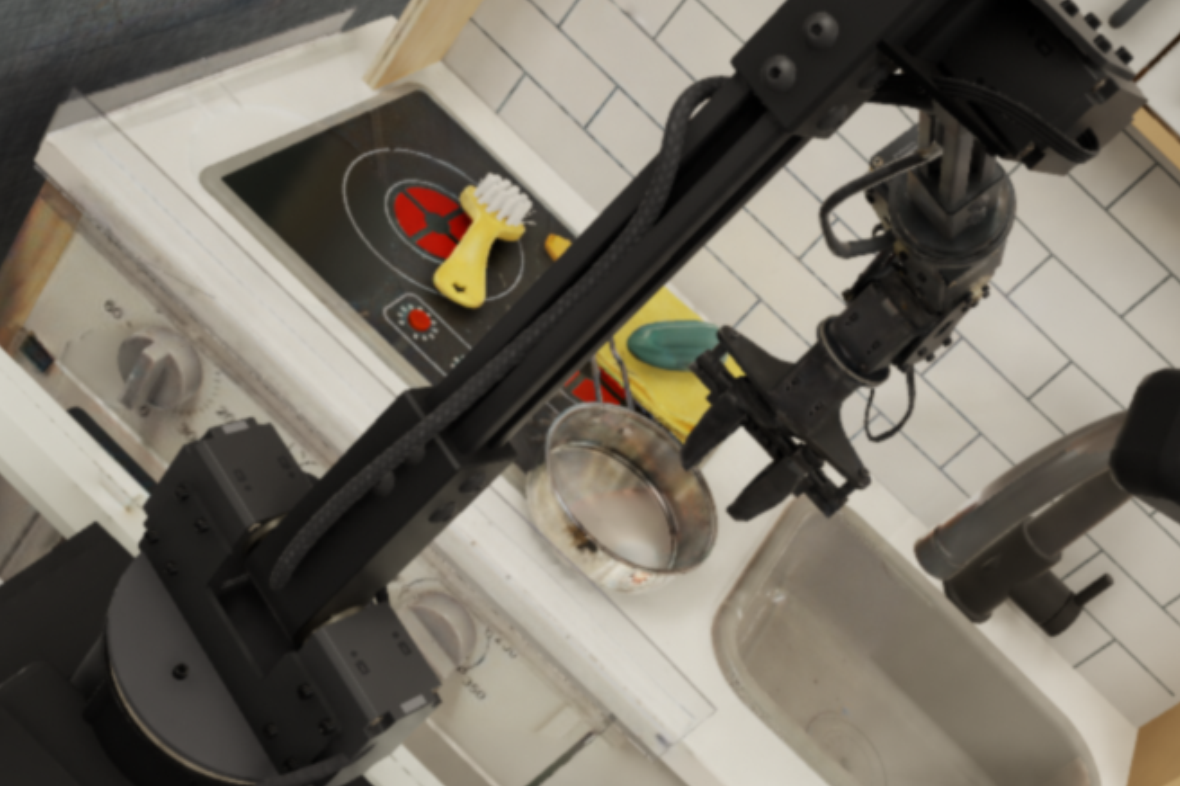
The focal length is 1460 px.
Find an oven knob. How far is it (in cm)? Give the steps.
Location: (148, 378)
Edge pixels: (118, 368), (201, 368)
Size in pixels = 201 - 118 = 83 px
Real size: about 4.1 cm
Distance from the camera = focal length * real size / size in pixels = 1460 * 4.1 / 83 = 72.1 cm
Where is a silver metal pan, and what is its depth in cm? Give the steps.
Location: (621, 479)
Edge pixels: (561, 412), (671, 579)
Size in pixels = sqrt((671 - 561)^2 + (579 - 412)^2) = 200 px
Real size: about 9.7 cm
Distance from the camera = focal length * real size / size in pixels = 1460 * 9.7 / 200 = 70.8 cm
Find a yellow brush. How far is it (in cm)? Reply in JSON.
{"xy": [486, 209], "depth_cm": 79.2}
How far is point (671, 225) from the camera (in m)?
0.362
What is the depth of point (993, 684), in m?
0.854
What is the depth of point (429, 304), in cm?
74.3
